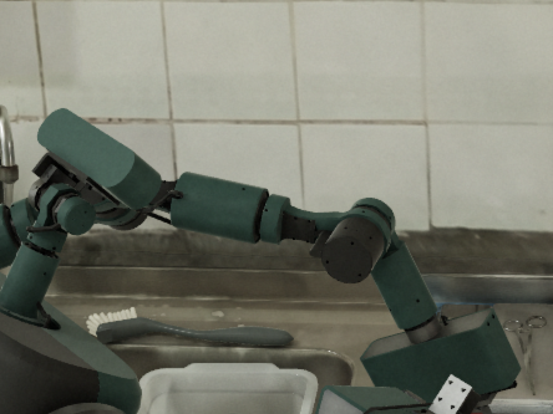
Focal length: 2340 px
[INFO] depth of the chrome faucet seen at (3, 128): 2.65 m.
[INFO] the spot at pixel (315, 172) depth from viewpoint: 2.78 m.
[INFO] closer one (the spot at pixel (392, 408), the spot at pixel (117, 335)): The spot at pixel (392, 408).
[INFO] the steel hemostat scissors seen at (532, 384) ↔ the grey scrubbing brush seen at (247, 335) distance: 0.36 m.
